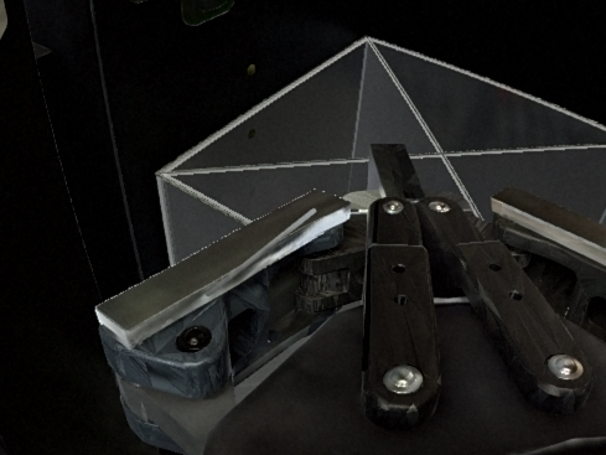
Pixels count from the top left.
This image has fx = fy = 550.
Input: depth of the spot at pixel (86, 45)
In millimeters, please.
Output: It's about 142 millimeters away.
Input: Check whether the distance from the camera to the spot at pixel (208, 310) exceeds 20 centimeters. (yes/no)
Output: No.
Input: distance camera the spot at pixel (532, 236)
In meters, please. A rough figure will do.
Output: The depth is 0.12 meters.
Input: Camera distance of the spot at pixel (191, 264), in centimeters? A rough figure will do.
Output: The spot at pixel (191, 264) sits about 10 centimeters away.
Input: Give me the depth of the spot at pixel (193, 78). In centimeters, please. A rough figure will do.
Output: Estimated at 18 centimeters.
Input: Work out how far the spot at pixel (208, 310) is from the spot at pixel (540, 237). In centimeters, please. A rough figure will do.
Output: Around 7 centimeters, point to point.
